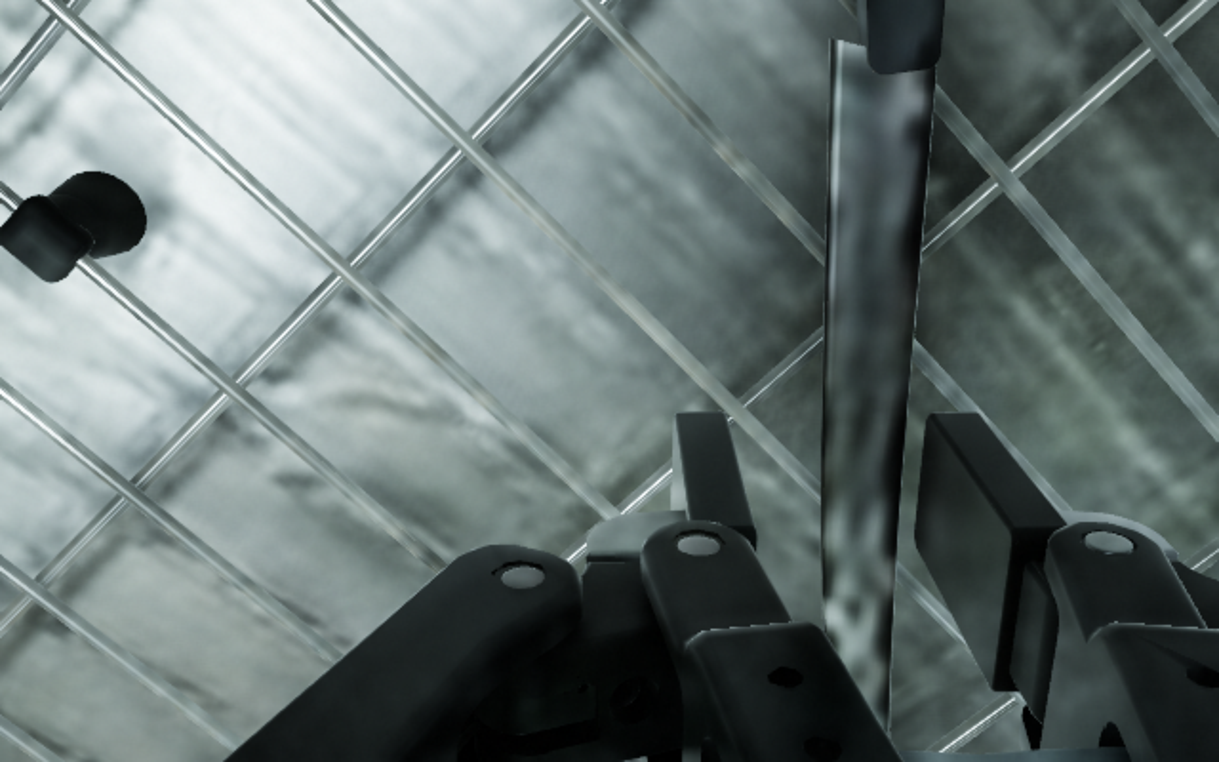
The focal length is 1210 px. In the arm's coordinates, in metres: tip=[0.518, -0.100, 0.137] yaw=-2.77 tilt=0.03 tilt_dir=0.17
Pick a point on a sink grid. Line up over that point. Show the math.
Sink grid: pixel (103, 202)
Going straight down, the gripper lands at: (784, 366)
Offset right in the image ≈ -0.110 m
Offset up in the image ≈ 0.032 m
Image right, in the arm's axes = (cos(yaw), sin(yaw)) = (cos(-2.77), sin(-2.77)) = (-0.932, -0.363)
Image up, in the arm's axes = (-sin(yaw), cos(yaw)) = (0.363, -0.932)
Move = offset right * image right + offset up * image up = -0.110 * (-0.932, -0.363) + 0.032 * (0.363, -0.932) = (0.114, 0.010) m
Target = tip + move = (0.518, -0.100) + (0.114, 0.010) = (0.632, -0.090) m
Length of the move = sqrt(0.114^2 + 0.010^2) = 0.114 m
Already lined up (within 0.02 m)? 0.114 >= 0.02, so no
